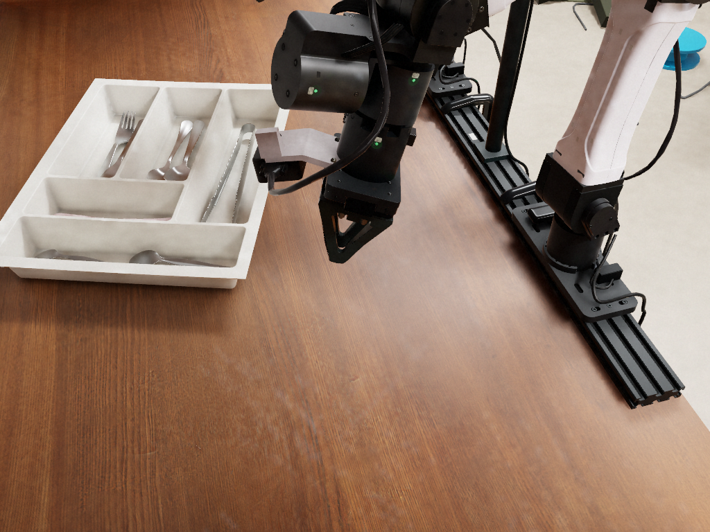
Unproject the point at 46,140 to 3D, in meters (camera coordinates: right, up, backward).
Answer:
(-0.488, 0.198, -1.109)

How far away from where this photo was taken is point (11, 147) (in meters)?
1.096

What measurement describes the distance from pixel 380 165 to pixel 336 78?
0.317ft

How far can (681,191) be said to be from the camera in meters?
2.191

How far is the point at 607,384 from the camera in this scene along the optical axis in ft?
2.531

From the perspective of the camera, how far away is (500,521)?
26.02 inches

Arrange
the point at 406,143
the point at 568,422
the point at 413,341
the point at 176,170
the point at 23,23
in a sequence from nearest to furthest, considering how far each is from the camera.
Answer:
the point at 406,143 → the point at 568,422 → the point at 413,341 → the point at 176,170 → the point at 23,23

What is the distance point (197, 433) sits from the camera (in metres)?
0.729

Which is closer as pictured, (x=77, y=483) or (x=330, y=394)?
(x=77, y=483)

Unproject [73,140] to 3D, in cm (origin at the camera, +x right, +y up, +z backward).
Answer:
(-41.6, 18.5, -103.8)

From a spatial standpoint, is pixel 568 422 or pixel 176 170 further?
pixel 176 170

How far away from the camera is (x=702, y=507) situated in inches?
26.38

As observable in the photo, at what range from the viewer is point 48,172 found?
972 mm

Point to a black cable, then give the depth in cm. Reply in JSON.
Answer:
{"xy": [510, 101], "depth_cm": 97.4}

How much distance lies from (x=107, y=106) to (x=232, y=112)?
204mm

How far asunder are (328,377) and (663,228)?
5.273 ft

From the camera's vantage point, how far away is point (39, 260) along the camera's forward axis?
33.29 inches

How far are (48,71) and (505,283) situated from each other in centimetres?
91.5
